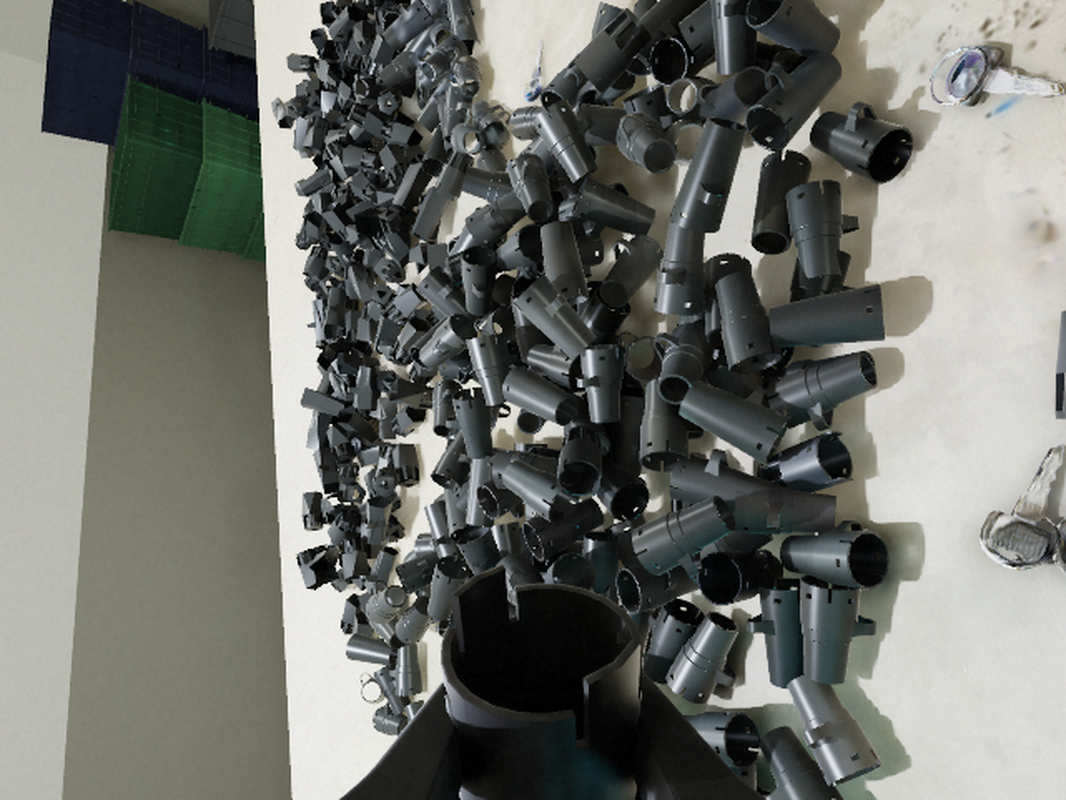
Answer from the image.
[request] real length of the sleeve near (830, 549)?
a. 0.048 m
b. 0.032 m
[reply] a
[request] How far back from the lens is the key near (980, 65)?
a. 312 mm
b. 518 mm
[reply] a
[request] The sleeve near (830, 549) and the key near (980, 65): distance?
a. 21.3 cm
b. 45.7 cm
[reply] a
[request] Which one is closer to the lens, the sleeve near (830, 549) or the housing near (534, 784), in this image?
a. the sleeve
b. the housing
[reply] b
